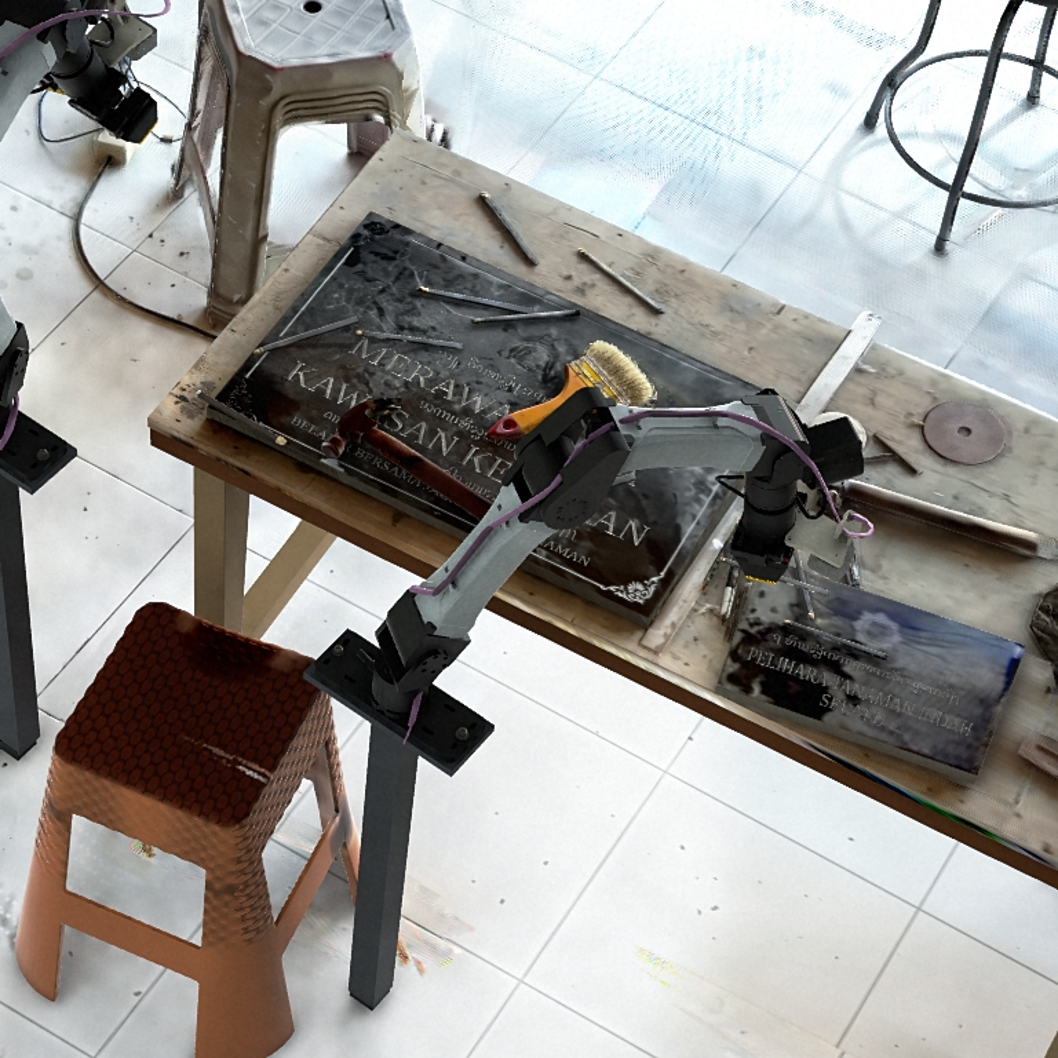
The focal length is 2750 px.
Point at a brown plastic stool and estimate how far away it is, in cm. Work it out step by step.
Pixel: (177, 700)
Opposite edges: (152, 961), (272, 643)
Span in pixels = sqrt((272 - 152)**2 + (961 - 643)**2) = 340 px
True span ~ 43.2 cm
Depth = focal length * true span / span in pixels = 2750 * 43.2 / 340 = 349.4 cm
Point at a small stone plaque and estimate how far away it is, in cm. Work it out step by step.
Pixel: (933, 668)
Opposite edges: (738, 623), (1000, 714)
Span in pixels = sqrt((1000 - 738)**2 + (714 - 623)**2) = 277 px
True span ~ 31.7 cm
Depth = focal length * true span / span in pixels = 2750 * 31.7 / 277 = 314.7 cm
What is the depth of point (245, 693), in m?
3.332
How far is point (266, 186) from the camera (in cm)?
412.5
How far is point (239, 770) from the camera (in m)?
3.262
